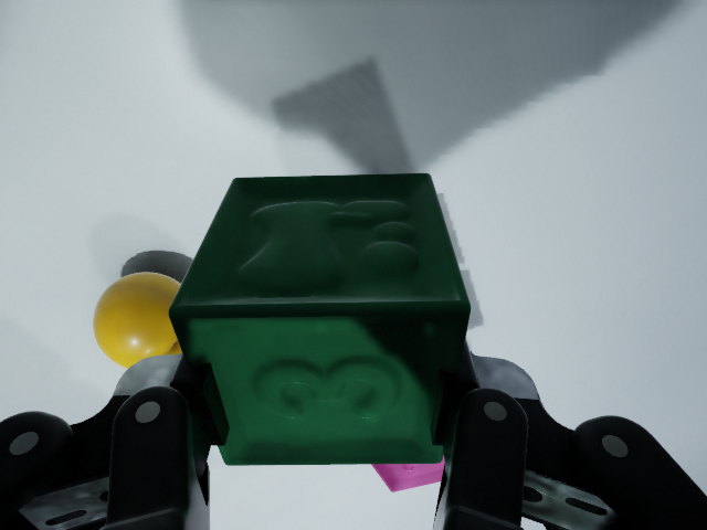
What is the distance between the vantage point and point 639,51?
21.6 centimetres

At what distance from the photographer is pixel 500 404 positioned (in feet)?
0.258

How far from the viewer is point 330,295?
0.279 feet

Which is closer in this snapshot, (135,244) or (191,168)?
(191,168)

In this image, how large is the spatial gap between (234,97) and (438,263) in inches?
6.95

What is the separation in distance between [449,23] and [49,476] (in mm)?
221

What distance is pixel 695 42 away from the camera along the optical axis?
0.215 m

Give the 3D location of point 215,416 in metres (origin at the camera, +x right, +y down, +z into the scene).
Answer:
(-0.029, 0.032, 0.092)

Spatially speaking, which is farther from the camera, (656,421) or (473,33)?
(656,421)

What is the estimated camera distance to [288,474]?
0.445 metres

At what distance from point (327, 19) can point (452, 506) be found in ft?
0.676

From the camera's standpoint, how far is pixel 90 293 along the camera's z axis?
296 millimetres

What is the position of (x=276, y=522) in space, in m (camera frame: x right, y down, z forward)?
(-0.089, 0.298, 0.509)

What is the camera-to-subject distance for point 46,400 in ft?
1.189

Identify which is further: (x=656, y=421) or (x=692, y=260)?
(x=656, y=421)

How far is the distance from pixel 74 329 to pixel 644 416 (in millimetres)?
485

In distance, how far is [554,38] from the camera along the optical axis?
211 mm
